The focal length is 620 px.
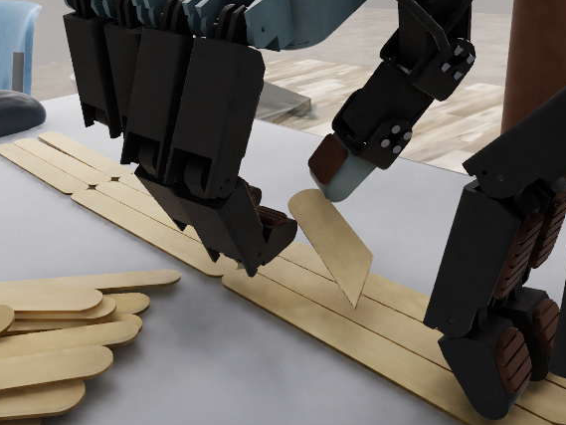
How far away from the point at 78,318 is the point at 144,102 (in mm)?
92

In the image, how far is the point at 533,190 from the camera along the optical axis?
19.3 centimetres

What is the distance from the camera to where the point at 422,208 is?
0.354 meters

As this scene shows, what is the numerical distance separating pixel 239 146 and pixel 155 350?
8.8 centimetres

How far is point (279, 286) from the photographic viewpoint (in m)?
0.276

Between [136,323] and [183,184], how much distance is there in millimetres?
66

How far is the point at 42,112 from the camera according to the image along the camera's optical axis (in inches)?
21.59

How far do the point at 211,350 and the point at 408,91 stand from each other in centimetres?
12.9

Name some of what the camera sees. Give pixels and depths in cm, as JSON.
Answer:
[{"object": "cut wooden popsicle stick", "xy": [312, 216], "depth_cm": 27.2}]

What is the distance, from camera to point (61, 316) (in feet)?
0.814

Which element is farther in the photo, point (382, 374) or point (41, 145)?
point (41, 145)

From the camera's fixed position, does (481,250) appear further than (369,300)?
No

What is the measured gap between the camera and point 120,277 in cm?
28.5

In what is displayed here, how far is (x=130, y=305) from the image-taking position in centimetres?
26.4

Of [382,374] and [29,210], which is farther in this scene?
[29,210]

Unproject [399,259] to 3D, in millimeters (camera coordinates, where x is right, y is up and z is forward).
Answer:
(54, -22, 301)

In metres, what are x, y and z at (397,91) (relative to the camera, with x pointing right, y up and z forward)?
(0.046, 0.049, 0.256)

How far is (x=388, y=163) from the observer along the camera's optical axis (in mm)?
269
